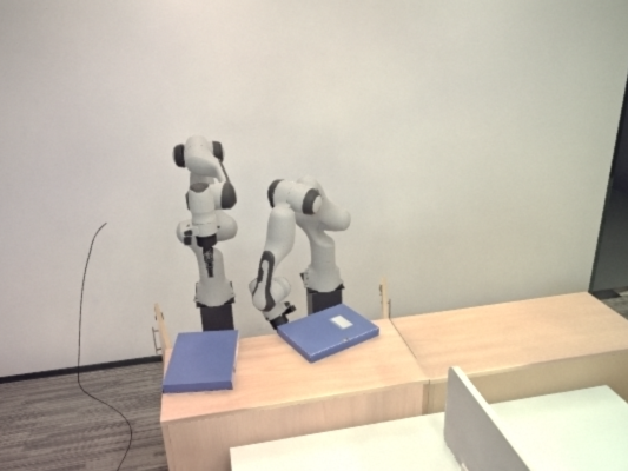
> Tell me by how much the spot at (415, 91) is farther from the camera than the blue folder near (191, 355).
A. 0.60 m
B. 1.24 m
B
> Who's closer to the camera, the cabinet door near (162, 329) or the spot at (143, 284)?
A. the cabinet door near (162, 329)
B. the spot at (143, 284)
A
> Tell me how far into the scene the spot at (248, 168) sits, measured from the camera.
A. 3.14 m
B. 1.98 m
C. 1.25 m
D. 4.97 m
A
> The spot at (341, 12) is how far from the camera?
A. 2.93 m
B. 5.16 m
A
